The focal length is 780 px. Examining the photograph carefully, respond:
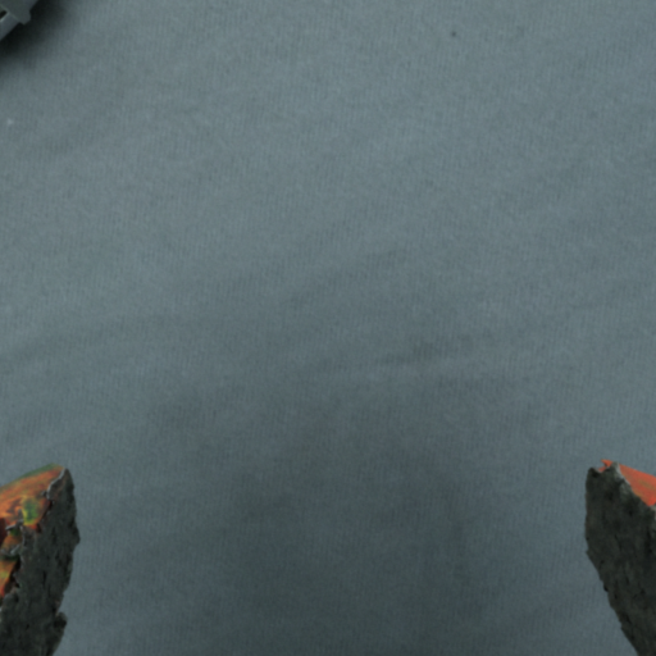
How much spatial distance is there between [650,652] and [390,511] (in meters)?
0.118

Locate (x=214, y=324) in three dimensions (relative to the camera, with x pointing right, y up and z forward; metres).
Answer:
(-0.029, 0.001, 0.191)

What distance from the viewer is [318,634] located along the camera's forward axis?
0.203 metres

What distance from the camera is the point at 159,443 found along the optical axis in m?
0.194

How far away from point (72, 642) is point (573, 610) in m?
0.125

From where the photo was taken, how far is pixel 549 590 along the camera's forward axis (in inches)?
8.12

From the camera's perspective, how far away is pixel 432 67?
18.8 cm

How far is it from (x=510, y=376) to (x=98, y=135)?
0.118m

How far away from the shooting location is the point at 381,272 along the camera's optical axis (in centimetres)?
19.3

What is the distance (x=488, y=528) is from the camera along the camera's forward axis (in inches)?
8.00

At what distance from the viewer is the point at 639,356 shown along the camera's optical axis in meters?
0.201

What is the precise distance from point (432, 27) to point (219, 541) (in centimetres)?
13.7

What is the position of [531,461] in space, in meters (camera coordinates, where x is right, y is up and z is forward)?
(0.049, -0.032, 0.202)

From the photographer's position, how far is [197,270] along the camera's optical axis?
7.45 inches

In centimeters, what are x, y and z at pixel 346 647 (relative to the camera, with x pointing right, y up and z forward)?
(0.3, -7.8, 20.4)

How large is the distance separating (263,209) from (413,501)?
81 millimetres

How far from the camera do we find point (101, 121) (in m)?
0.183

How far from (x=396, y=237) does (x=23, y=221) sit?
0.093m
